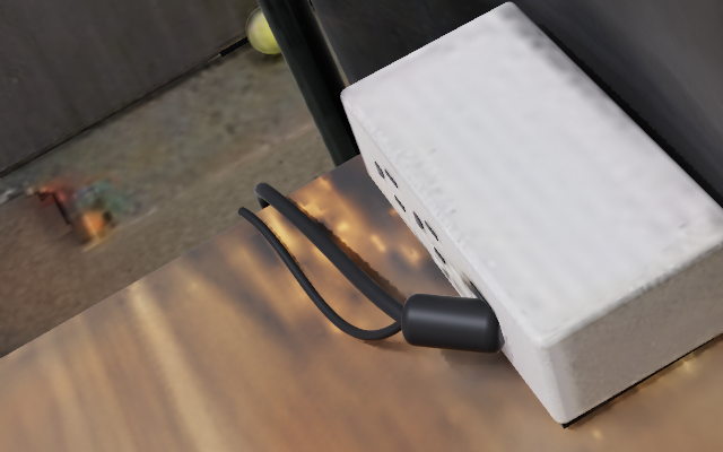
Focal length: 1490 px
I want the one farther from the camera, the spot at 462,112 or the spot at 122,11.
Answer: the spot at 122,11
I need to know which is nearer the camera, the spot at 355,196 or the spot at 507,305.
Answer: the spot at 507,305
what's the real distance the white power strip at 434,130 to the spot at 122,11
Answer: 58.6 inches
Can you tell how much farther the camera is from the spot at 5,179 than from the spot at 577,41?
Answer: 57.7 inches
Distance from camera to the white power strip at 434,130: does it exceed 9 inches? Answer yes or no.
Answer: yes
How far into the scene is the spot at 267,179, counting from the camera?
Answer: 72.8 inches
